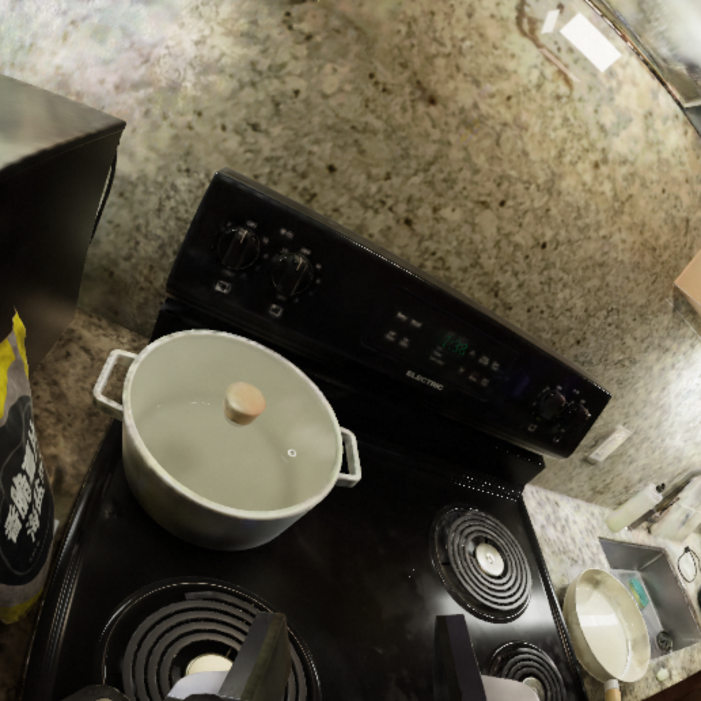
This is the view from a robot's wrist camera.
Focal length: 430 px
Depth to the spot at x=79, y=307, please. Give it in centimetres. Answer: 64.6 cm
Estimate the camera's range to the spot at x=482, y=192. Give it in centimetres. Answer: 56.5 cm
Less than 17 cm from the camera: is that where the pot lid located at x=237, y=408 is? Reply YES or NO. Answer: NO
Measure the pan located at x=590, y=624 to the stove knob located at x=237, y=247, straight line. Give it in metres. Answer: 0.959 m
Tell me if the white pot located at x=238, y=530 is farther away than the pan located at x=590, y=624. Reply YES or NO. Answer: NO
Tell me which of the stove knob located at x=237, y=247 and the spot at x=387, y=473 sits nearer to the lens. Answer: the stove knob located at x=237, y=247
